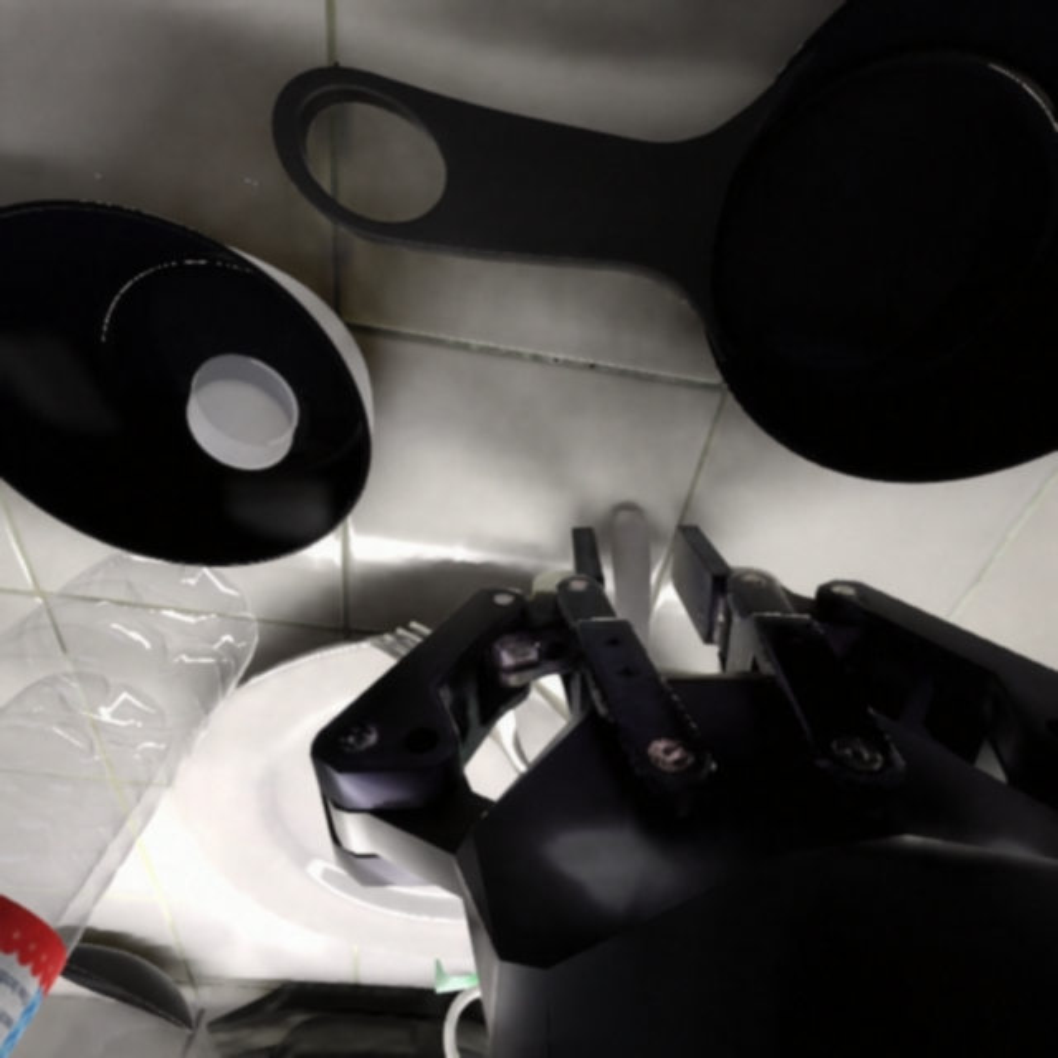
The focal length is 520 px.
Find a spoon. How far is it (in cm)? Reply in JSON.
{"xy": [625, 551], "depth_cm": 16.7}
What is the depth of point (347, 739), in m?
0.081
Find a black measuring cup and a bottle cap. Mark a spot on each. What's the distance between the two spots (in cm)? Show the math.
Black measuring cup: at (855, 303), depth ≈ 12.4 cm
Bottle cap: at (245, 400), depth ≈ 14.4 cm
Offset in the image plane ≈ 15.8 cm
Depth offset = 14.4 - 12.4 = 2.0 cm
Straight-line distance = √(offset in the image plane² + depth offset²) = √(15.8² + 2.0²) = 15.9 cm
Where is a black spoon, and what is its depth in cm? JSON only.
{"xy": [133, 981], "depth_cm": 30.8}
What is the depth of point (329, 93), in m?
0.084
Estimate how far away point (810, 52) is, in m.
0.078
